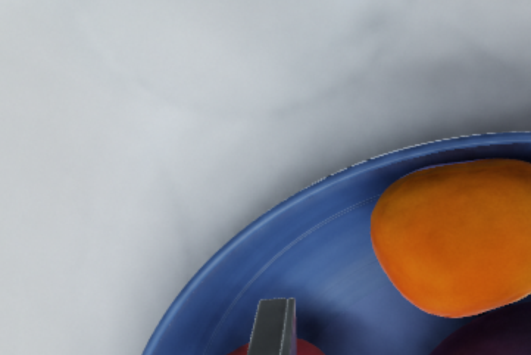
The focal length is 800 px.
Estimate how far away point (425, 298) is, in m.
0.224
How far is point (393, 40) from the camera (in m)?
0.246
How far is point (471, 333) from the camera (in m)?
0.242
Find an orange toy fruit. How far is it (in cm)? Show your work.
Pixel: (471, 265)
Edge pixels: (454, 162), (502, 306)
Size in pixels = √((502 − 454)² + (306 − 162)²) = 152 px
True size ≈ 4.2 cm
Depth = focal length × true size ÷ size in pixels = 800 × 4.2 ÷ 152 = 22.1 cm
